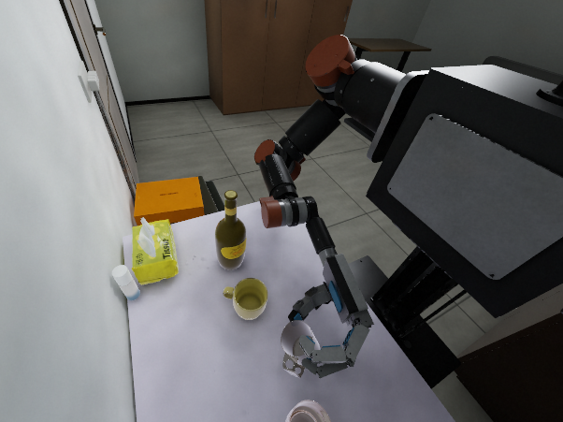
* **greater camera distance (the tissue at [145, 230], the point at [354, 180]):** The point at [354, 180]
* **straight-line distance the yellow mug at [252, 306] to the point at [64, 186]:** 0.49 metres
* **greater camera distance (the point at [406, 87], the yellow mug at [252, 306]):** The yellow mug at [252, 306]
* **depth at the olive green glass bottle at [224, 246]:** 0.63 metres
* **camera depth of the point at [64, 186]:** 0.40 metres
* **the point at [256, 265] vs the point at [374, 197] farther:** The point at [256, 265]
